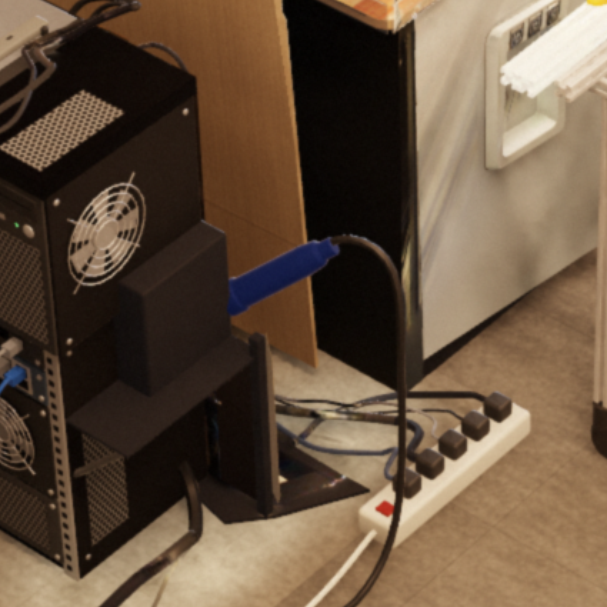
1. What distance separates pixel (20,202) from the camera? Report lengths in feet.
11.1
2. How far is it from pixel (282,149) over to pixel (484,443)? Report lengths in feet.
1.3
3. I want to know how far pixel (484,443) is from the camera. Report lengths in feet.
12.5
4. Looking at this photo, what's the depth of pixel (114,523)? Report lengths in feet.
12.2
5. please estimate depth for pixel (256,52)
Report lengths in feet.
12.0
